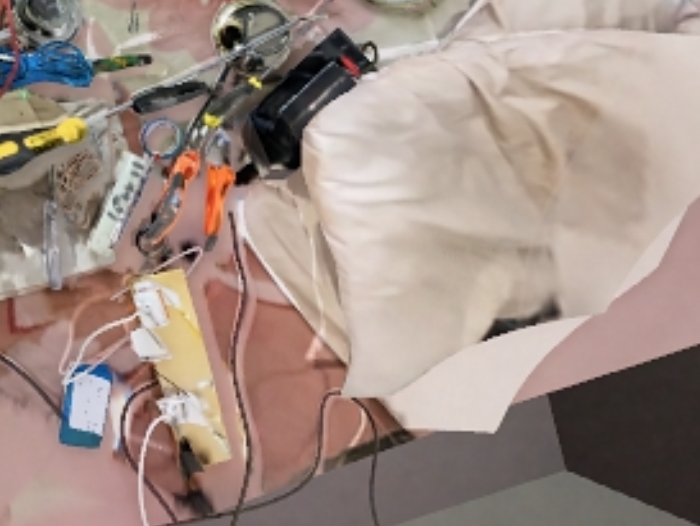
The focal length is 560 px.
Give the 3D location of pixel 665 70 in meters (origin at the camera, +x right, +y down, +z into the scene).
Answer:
(0.386, -0.237, 0.762)

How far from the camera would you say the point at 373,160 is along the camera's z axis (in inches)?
25.08

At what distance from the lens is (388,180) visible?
2.088 ft

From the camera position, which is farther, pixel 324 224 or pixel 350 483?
pixel 350 483

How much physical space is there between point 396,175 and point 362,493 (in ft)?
3.08

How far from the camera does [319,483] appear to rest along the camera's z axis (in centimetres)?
129.8

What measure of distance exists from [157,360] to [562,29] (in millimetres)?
674

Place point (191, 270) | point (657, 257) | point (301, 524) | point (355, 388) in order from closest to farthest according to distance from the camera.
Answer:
1. point (355, 388)
2. point (191, 270)
3. point (657, 257)
4. point (301, 524)

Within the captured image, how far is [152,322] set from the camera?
0.59m

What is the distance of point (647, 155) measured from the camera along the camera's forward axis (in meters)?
0.73

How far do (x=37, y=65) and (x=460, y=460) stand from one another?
1.23m

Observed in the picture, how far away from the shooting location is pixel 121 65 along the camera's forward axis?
2.224 feet

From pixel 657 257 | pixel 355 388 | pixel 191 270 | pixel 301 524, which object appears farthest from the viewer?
pixel 301 524

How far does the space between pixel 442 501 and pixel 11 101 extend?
4.072 feet

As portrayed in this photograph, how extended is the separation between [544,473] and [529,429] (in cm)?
11.5

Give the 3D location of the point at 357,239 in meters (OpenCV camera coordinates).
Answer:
(0.006, -0.024, 0.627)

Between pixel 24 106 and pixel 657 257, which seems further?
pixel 657 257

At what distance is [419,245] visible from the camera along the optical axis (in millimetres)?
633

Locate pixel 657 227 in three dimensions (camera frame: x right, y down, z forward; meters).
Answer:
(0.355, -0.040, 0.713)

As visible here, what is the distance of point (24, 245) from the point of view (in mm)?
626

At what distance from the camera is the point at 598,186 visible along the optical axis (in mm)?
703

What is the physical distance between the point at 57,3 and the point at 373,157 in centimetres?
40.4

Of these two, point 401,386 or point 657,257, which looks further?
point 657,257
